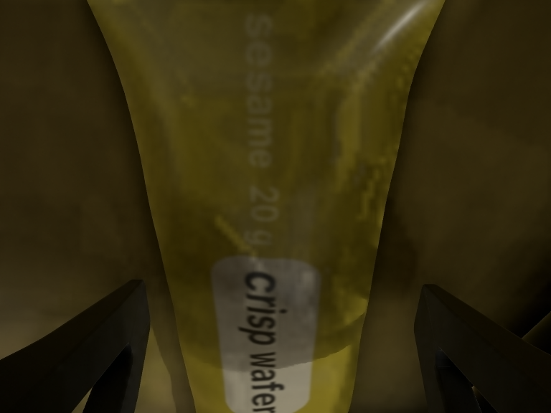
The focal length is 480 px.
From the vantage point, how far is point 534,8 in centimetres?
7.5

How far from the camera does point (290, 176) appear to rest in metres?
0.08

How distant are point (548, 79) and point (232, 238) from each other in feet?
0.20

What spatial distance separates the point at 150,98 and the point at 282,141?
0.068 ft

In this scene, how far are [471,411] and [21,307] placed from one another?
108mm

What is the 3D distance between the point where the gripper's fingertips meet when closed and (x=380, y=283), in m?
0.02

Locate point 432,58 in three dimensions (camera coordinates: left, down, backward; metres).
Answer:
(-0.026, -0.025, -0.080)

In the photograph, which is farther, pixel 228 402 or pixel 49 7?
pixel 228 402

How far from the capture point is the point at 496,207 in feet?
0.33

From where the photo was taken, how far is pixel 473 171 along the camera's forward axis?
0.10 m

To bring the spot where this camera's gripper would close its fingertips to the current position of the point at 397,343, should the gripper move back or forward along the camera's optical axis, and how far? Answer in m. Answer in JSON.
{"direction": "forward", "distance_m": 0.020}

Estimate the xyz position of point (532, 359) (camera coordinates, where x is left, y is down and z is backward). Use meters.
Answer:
(-0.038, 0.023, -0.072)

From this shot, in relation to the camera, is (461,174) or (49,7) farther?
(461,174)

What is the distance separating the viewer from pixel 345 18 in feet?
0.21

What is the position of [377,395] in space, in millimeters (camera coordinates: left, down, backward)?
(-32, 59, -151)

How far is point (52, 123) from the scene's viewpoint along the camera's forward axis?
0.09 metres

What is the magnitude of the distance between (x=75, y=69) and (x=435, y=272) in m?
0.09

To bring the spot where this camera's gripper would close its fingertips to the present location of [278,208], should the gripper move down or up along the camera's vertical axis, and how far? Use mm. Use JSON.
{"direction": "up", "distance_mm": 22}

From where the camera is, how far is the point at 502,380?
74 mm

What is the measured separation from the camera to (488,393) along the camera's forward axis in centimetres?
7.8

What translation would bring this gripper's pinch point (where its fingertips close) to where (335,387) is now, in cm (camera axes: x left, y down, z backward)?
(-1.3, 2.3, -1.0)

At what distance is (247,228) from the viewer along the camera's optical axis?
8.4 cm

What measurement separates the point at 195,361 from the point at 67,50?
7.6 centimetres

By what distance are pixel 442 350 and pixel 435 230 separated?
0.03 meters

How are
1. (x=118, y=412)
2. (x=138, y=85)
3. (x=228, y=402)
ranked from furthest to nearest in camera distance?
(x=228, y=402) > (x=118, y=412) > (x=138, y=85)

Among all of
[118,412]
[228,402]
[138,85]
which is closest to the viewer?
[138,85]

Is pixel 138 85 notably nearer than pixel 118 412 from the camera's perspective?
Yes
